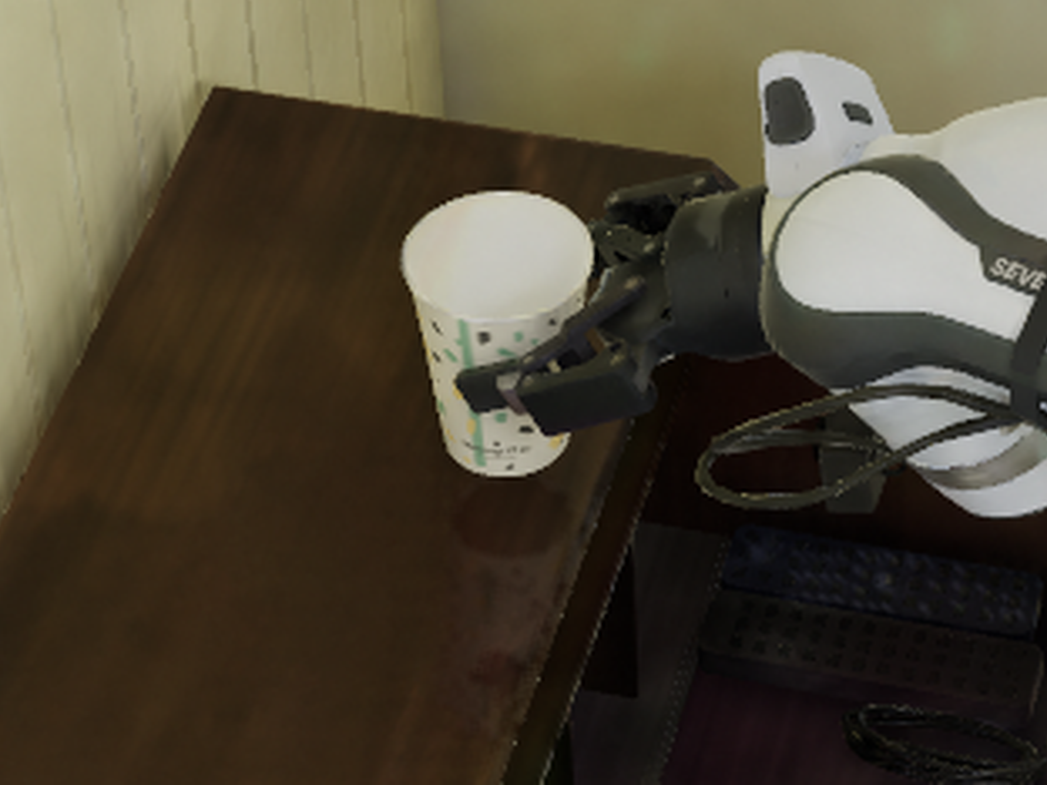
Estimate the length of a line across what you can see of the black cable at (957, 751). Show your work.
True span ≈ 10.5 cm
Opposite edges: (842, 728), (1046, 769)
Span in the image = √((1046 - 842)² + (769 - 728)²) = 208 px
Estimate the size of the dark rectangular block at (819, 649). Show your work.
True span ≈ 17.5 cm
Opposite edges: (701, 628), (1036, 689)
Span in the image = √((1036 - 701)² + (689 - 628)²) = 341 px
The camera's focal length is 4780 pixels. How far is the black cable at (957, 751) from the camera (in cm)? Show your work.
Distance = focal length × true span / span in the image = 4780 × 10.5 / 208 = 241.3 cm
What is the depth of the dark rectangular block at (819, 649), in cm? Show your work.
Distance = focal length × true span / span in the image = 4780 × 17.5 / 341 = 245.3 cm
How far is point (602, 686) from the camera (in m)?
2.486
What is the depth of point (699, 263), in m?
2.093
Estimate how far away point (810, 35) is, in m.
2.914
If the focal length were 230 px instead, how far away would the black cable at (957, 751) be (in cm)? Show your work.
Distance = focal length × true span / span in the image = 230 × 10.5 / 208 = 11.6 cm
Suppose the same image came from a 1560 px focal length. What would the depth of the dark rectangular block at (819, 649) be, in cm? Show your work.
Distance = focal length × true span / span in the image = 1560 × 17.5 / 341 = 80.1 cm
